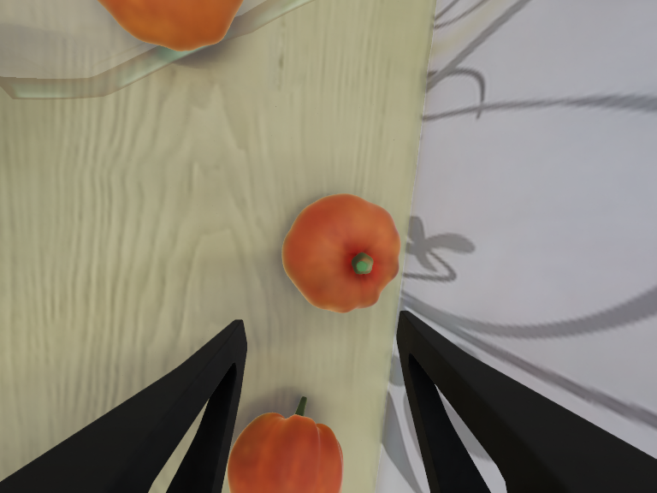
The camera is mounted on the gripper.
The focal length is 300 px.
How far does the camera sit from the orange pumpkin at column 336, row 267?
Depth: 179 millimetres.
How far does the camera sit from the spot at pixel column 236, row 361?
Depth: 99 millimetres.
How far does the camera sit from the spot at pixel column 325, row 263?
Depth: 176 millimetres.
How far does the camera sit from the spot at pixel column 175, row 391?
Depth: 64 millimetres.
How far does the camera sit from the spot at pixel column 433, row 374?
Depth: 78 millimetres.
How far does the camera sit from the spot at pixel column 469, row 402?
Depth: 61 millimetres.
